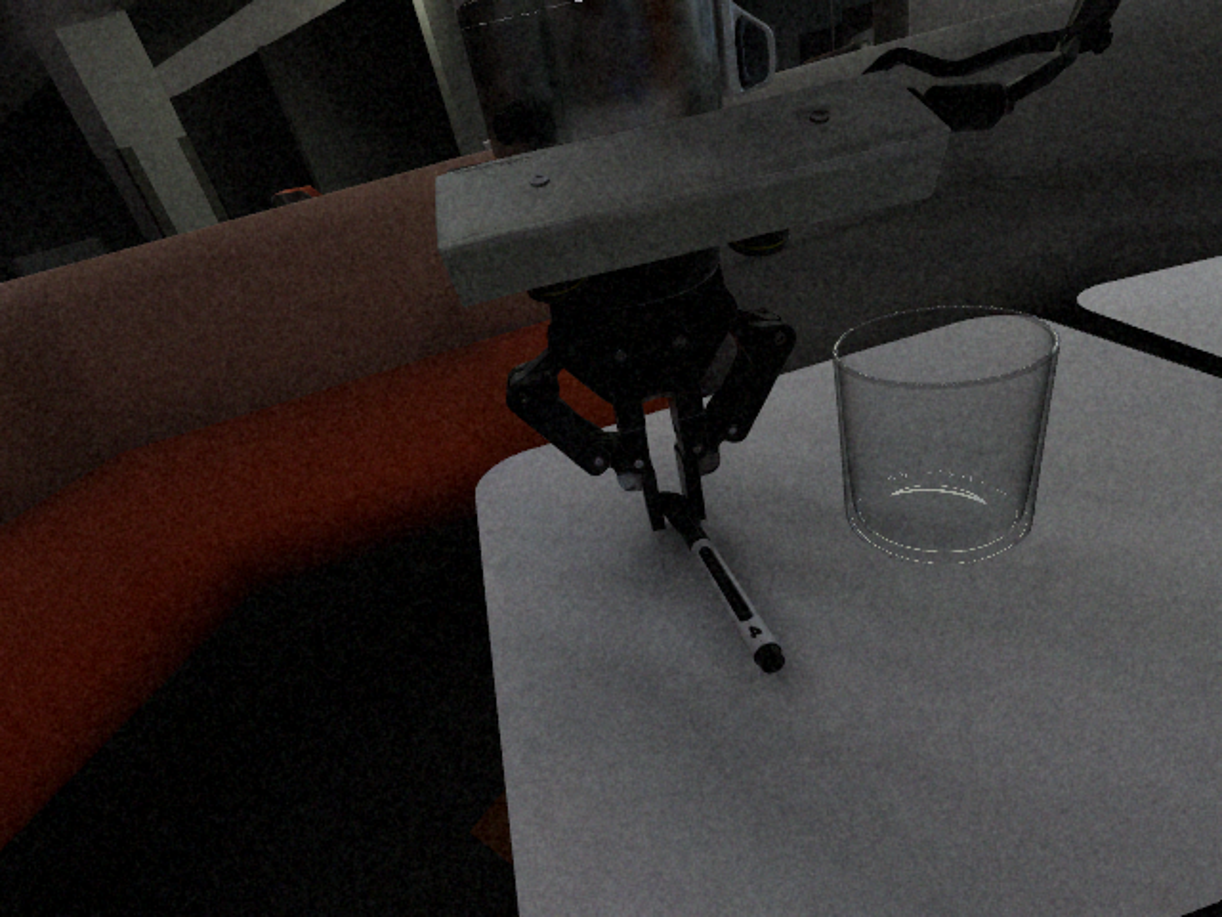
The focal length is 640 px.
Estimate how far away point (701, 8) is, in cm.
20.2
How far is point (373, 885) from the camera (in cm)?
86.4
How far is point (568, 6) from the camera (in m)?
0.19
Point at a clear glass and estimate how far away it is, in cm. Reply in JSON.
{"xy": [911, 474], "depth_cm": 25.3}
